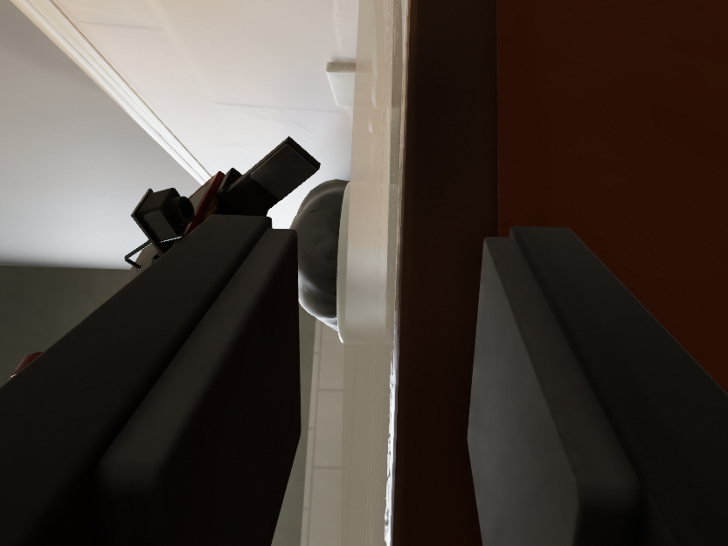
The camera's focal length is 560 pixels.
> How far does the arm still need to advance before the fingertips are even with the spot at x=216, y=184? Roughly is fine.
33 cm.
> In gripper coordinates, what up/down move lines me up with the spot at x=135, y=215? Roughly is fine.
7 cm down.
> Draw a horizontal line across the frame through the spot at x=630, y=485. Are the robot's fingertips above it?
Yes.
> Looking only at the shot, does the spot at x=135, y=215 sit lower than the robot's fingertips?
No.
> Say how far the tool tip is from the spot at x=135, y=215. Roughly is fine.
31 cm.
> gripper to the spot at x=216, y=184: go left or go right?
Left.
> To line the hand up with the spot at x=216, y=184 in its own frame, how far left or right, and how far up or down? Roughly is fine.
13 cm left and 7 cm down.
